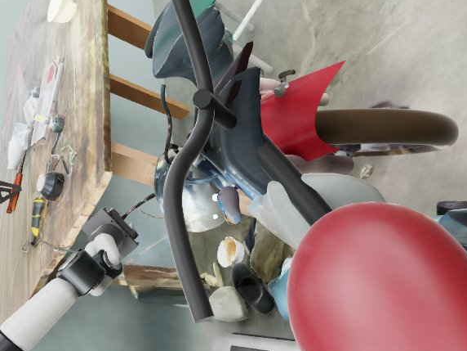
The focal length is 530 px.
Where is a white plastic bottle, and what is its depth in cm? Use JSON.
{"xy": [14, 150], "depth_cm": 175.1}
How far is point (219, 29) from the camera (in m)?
0.815
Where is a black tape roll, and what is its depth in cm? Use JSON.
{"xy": [46, 186], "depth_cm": 143.0}
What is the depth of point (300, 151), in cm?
115.4
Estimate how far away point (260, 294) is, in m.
2.064
